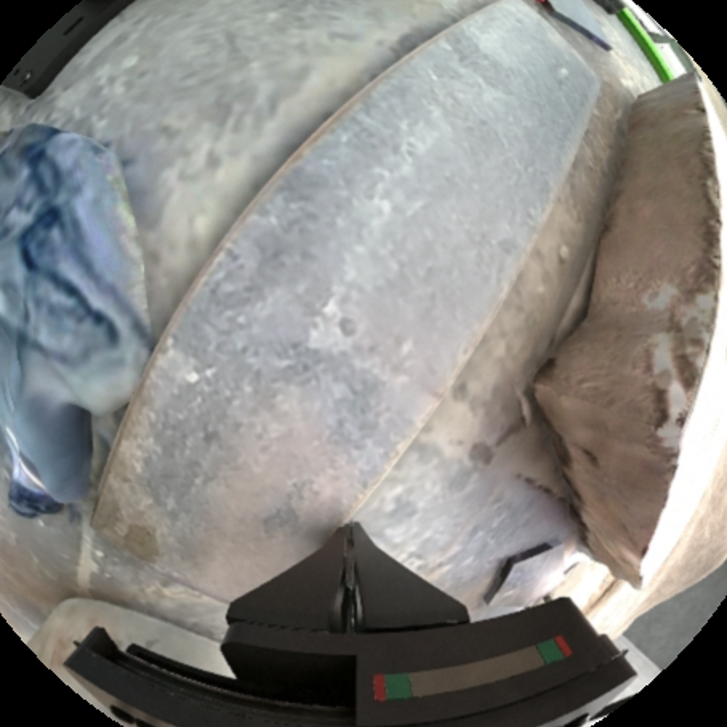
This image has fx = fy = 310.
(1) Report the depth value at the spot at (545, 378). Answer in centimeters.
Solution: 12.2 cm
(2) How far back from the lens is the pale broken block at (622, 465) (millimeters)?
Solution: 90 mm
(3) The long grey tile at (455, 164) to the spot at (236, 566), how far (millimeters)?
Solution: 184 mm
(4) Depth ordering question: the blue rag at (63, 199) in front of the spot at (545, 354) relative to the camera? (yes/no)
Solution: Yes
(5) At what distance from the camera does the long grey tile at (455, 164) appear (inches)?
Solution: 3.6 in
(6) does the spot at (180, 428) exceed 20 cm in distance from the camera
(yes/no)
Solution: No
